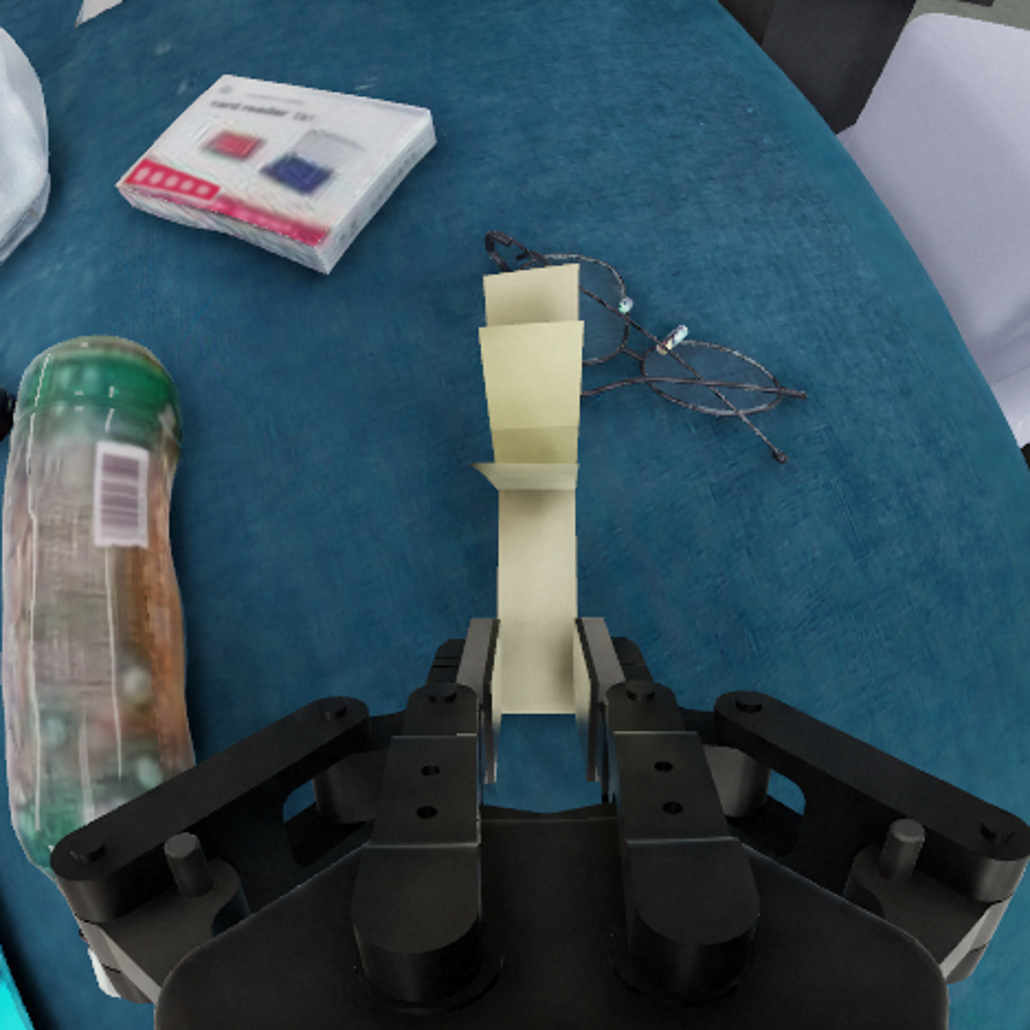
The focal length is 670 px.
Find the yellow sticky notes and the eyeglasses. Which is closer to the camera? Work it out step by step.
Yellow sticky notes: at (550, 361), depth ≈ 12.2 cm
Eyeglasses: at (730, 372), depth ≈ 23.8 cm
Compare the depths: 12.2 < 23.8
Closer: yellow sticky notes
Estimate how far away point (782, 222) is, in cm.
26.1
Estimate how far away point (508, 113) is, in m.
0.274
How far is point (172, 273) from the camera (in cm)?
25.4
